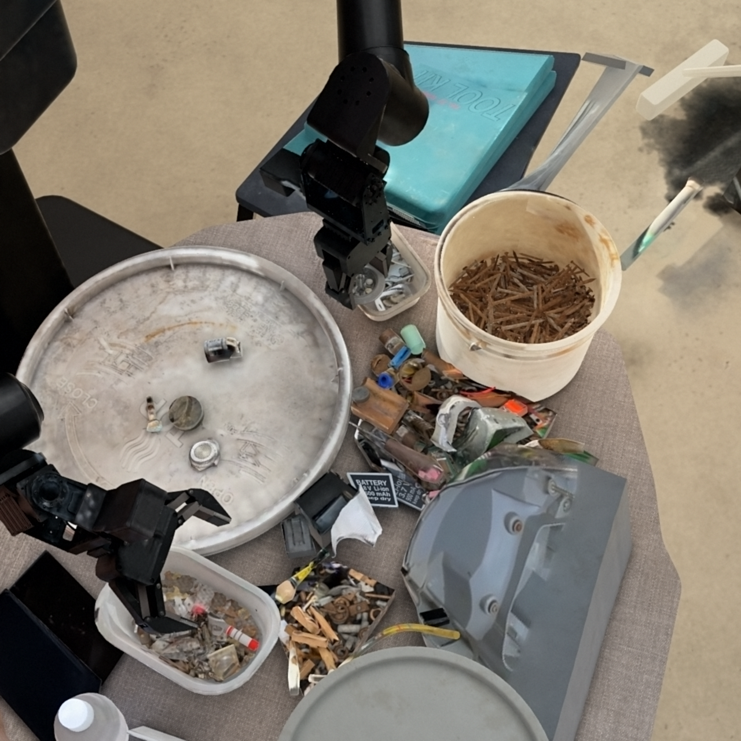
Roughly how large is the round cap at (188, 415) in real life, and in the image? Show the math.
Real span ≈ 4.5 cm
Edge pixels: (174, 401), (199, 426)
Span in the image = √((199 − 174)² + (426 − 401)²) = 35 px
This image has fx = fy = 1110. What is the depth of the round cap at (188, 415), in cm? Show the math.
Distance = focal length × real span / span in the image = 1110 × 4.5 / 35 = 142.7 cm
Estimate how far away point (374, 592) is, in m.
1.290
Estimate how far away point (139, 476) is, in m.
1.377
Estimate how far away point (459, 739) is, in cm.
103.7
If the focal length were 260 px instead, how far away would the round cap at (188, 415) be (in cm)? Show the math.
Distance = focal length × real span / span in the image = 260 × 4.5 / 35 = 33.4 cm
